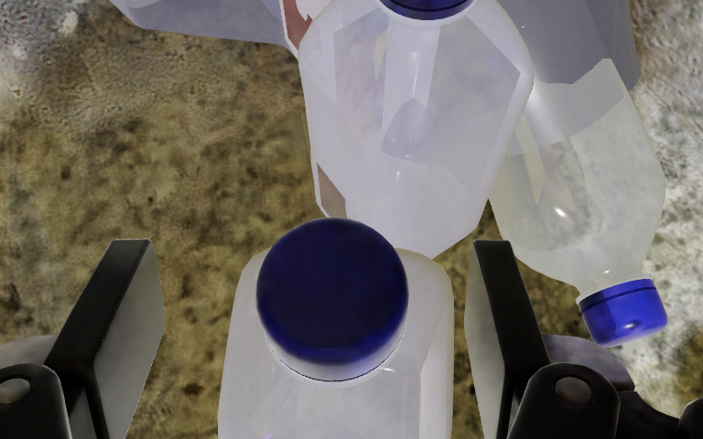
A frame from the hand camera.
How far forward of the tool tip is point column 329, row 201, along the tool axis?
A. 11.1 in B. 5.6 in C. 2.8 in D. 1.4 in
B. 5.6 in
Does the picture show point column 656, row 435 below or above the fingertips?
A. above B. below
B. below
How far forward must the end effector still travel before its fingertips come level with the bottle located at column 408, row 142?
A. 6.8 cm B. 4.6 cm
A. 6.8 cm
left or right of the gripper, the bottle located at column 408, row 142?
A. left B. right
B. right
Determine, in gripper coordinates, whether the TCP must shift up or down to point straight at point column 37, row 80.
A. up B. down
B. down
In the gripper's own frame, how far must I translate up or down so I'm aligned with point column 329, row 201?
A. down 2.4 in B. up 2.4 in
A. down 2.4 in
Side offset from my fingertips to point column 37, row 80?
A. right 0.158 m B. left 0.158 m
B. left 0.158 m
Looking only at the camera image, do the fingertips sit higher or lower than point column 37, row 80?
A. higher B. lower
B. lower
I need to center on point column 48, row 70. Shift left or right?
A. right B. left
B. left
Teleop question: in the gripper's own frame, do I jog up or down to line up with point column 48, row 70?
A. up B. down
B. down
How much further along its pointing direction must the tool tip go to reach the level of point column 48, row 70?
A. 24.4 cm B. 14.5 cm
A. 24.4 cm
